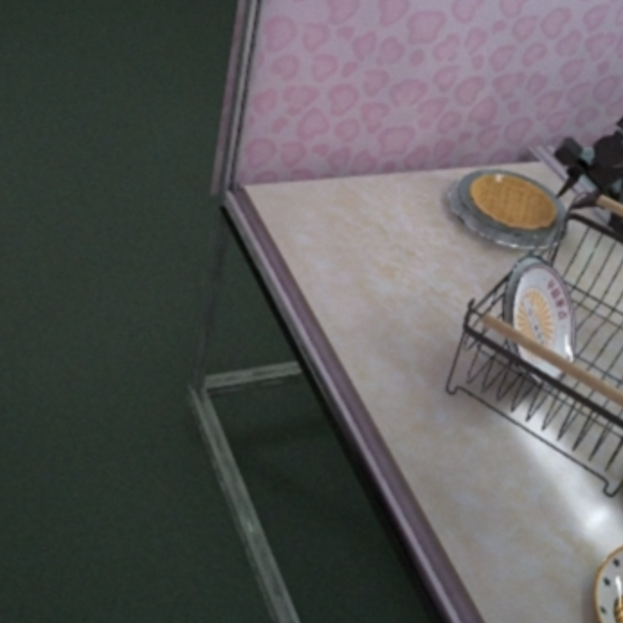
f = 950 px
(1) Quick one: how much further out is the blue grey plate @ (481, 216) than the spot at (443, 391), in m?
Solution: 0.33 m
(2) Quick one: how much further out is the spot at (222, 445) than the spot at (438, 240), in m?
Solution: 0.31 m
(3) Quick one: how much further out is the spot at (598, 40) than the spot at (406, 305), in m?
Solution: 0.35 m
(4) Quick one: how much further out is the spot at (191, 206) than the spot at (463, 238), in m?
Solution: 1.16 m
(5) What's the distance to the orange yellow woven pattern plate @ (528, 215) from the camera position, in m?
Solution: 1.92 m
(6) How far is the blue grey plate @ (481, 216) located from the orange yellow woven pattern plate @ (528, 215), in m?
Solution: 0.11 m
